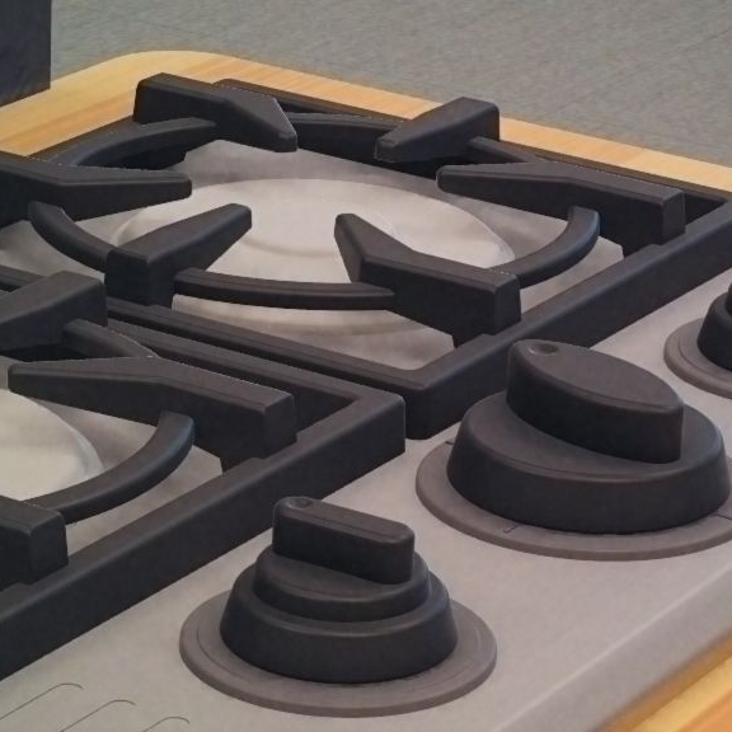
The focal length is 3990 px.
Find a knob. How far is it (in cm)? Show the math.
Pixel: (552, 426)
Endpoints: (471, 407), (730, 494)
Span in pixels = √((730 - 471)² + (494 - 407)²) = 273 px
Real span ≈ 4.7 cm
Depth = focal length × real span / span in pixels = 3990 × 4.7 / 273 = 68.7 cm
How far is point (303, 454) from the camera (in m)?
0.658
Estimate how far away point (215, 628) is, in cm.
60.9
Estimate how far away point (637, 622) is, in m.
0.625
